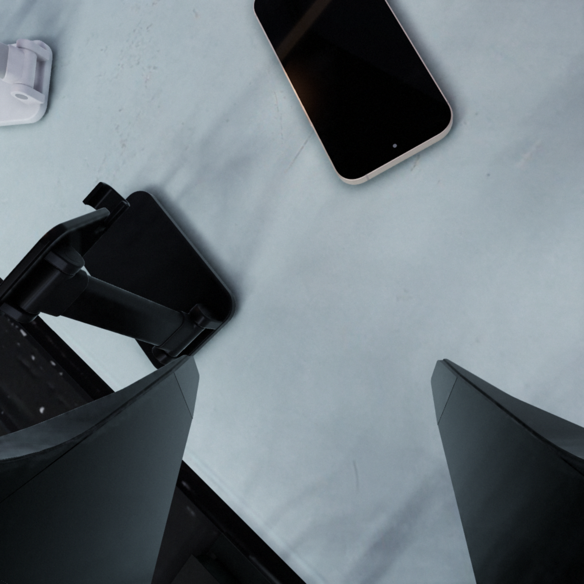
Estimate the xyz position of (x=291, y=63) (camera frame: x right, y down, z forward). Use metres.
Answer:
(0.000, -0.140, 0.294)

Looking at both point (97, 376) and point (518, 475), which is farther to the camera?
point (97, 376)

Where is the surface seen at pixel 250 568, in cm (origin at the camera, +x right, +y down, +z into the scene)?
(-2.4, 16.0, 27.8)

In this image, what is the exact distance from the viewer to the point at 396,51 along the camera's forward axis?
0.275 metres

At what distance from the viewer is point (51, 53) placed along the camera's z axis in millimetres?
372

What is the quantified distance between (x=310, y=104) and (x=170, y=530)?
274 millimetres

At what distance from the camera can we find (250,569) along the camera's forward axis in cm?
27.8

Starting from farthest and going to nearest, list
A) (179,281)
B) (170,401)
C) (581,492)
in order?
(179,281) > (170,401) > (581,492)

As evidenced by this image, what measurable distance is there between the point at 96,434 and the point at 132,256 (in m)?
0.254

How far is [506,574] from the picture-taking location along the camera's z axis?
9.4 centimetres

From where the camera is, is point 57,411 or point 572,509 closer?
point 572,509

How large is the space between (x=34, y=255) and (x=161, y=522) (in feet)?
0.418

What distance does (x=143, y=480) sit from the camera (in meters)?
0.107

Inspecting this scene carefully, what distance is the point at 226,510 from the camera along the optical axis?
29.3 cm

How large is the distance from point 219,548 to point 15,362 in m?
0.200

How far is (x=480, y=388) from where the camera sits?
10.8 centimetres

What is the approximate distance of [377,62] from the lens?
278 millimetres
